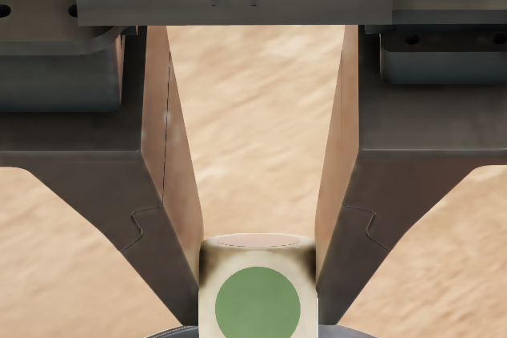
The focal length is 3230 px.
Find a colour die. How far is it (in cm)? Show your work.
Pixel: (245, 289)
Edges: (198, 300), (317, 300)
Span in pixels = 317 - 198 = 119 px
True span ≈ 2.1 cm
Distance = focal length × true span / span in pixels = 3230 × 2.1 / 119 = 57.0 cm
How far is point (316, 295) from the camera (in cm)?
56.4
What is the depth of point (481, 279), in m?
0.71
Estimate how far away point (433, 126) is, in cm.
51.4
